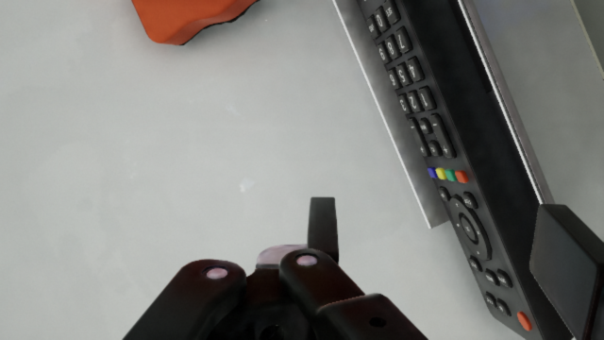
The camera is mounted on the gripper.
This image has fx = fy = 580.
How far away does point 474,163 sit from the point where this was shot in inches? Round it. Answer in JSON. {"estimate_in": 8}
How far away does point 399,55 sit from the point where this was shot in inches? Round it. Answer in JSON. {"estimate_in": 9}
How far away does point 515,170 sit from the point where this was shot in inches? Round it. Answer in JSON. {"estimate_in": 8}
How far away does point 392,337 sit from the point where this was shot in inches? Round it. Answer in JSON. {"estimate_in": 4}
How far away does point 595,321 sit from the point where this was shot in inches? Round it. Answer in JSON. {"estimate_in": 5}
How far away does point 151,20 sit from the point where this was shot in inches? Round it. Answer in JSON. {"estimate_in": 9}
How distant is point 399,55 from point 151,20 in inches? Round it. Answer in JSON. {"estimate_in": 4}
